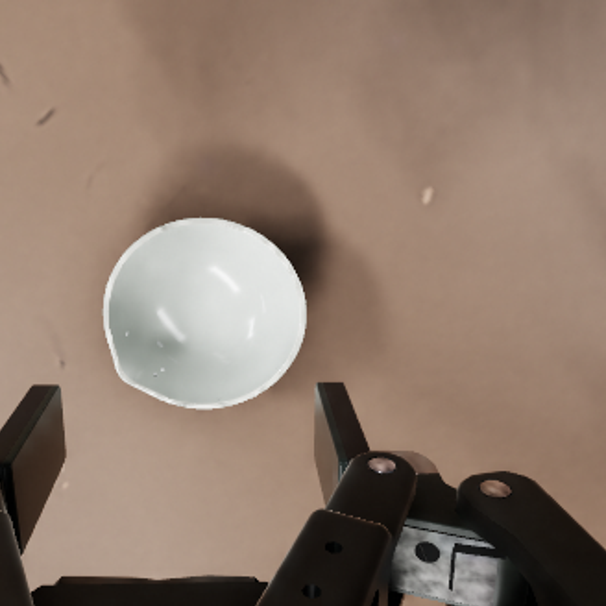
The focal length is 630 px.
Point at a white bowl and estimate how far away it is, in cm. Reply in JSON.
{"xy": [198, 329], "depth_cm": 23.2}
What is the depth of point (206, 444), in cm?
25.1
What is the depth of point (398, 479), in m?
0.110
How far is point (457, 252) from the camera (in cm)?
22.7
